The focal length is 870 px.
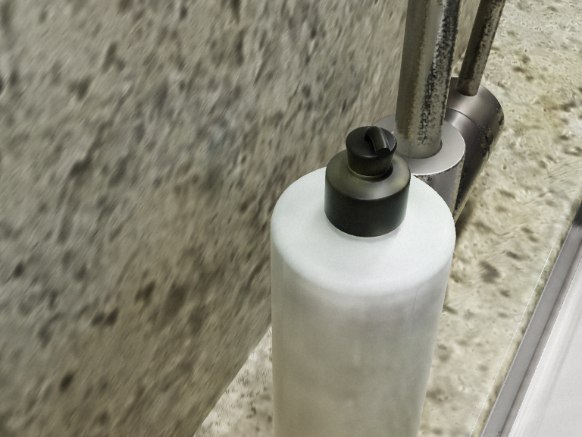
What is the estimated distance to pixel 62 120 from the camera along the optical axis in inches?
9.80

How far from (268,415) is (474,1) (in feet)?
1.20

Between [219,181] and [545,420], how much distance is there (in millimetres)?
371

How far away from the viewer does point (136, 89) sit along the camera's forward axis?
0.913 feet

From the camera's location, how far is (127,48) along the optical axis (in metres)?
0.27

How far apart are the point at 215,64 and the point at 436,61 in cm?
11.1

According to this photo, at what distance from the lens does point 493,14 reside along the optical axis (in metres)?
0.45

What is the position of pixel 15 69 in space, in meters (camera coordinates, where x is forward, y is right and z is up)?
(0.224, -0.071, 0.038)

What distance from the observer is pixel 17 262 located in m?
0.25

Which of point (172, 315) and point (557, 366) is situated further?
point (557, 366)

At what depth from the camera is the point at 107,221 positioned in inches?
11.38

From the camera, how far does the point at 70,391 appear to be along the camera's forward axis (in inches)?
12.00

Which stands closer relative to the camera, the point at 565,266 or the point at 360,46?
the point at 360,46

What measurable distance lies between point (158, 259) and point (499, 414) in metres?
0.30

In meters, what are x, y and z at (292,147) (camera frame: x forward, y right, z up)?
(0.417, 0.001, 0.034)

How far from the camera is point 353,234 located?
27.5 cm

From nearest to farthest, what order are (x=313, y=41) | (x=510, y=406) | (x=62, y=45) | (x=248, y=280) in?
1. (x=62, y=45)
2. (x=313, y=41)
3. (x=248, y=280)
4. (x=510, y=406)
